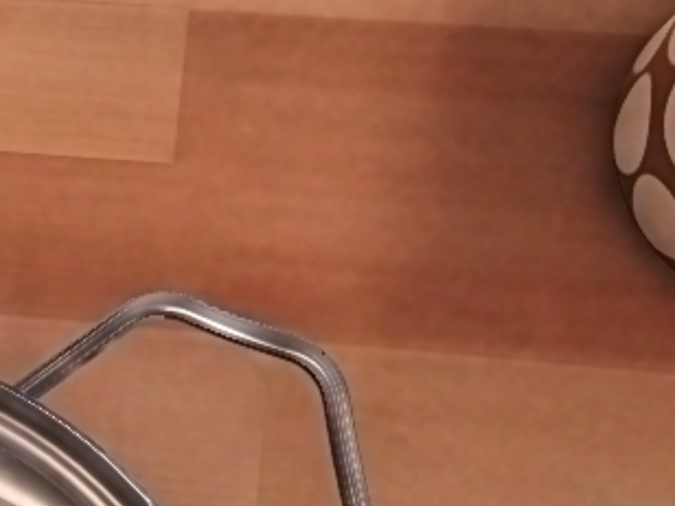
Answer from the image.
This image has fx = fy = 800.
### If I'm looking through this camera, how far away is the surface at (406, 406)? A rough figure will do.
Looks like 14 cm.

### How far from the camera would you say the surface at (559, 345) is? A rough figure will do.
Estimated at 15 cm.

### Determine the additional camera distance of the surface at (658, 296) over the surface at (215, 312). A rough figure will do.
Approximately 7 cm.

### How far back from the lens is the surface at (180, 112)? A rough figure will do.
Maybe 15 cm.

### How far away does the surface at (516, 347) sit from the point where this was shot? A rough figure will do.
I'd say 14 cm.

